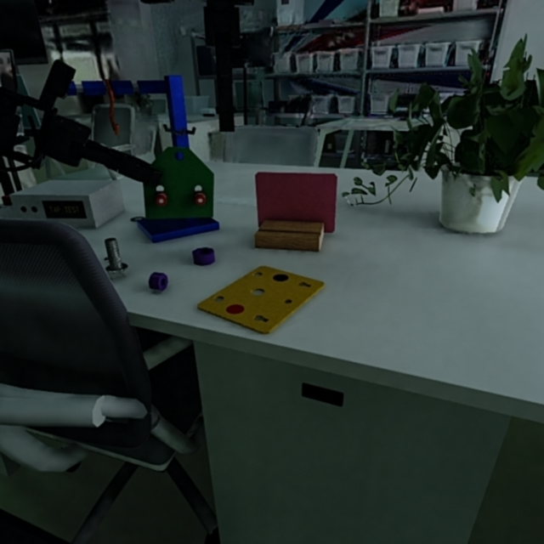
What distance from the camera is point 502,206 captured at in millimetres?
779

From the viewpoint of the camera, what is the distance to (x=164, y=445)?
707mm

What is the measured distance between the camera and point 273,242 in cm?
75.3

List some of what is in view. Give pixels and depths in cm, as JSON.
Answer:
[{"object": "green plate", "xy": [177, 171], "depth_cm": 70.9}, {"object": "yellow plate", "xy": [252, 308], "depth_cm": 54.9}, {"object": "blue stand", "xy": [176, 121], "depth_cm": 78.6}, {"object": "rack", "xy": [296, 239], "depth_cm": 74.0}, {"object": "pink plate", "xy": [279, 191], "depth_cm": 79.6}, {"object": "potted green plant", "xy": [502, 154], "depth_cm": 68.1}]

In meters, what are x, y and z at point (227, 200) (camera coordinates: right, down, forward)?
(-0.130, -0.209, 1.102)

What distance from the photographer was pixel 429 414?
0.45 meters

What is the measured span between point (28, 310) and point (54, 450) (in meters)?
0.30

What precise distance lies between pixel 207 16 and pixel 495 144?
0.54 m

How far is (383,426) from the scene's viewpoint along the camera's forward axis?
478 mm

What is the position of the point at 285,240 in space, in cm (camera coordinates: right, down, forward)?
(2.6, -6.3, 74.6)

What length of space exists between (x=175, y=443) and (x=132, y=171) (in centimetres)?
49.9

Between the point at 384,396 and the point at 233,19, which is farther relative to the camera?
the point at 233,19

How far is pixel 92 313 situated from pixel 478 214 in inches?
29.84

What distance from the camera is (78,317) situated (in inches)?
23.19

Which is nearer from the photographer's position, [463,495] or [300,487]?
[463,495]

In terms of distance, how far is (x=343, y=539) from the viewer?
604 mm

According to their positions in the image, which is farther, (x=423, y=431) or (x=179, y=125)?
(x=179, y=125)

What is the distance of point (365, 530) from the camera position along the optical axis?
0.57 m
